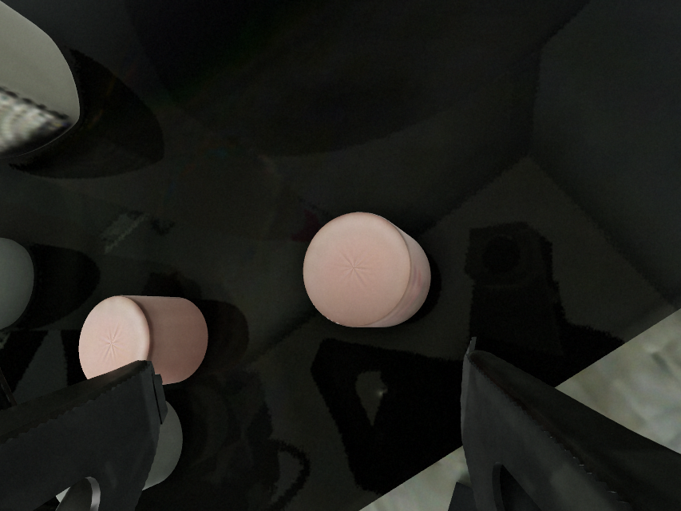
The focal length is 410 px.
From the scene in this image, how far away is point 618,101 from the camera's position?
8.6 centimetres

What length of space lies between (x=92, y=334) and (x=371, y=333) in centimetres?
7.0

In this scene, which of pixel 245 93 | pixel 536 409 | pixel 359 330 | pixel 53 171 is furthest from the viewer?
pixel 53 171

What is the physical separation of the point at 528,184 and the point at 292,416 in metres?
0.08

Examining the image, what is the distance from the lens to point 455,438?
3.50 inches

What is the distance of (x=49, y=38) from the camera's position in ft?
0.51

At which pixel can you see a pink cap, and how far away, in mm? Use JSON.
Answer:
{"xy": [393, 275], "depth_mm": 78}

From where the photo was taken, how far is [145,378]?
0.07 metres

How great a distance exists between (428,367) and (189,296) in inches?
2.82

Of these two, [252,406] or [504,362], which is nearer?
[504,362]

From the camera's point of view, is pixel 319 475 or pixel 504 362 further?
pixel 319 475

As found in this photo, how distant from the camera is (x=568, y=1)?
93mm

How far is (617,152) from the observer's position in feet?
0.28

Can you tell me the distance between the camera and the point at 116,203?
0.14 meters

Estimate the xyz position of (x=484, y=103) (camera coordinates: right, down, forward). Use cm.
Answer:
(3.5, -3.7, 9.7)

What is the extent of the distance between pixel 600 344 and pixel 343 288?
0.05 meters

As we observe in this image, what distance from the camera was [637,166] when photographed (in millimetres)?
83

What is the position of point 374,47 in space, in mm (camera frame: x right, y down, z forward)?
(9, -56, 111)
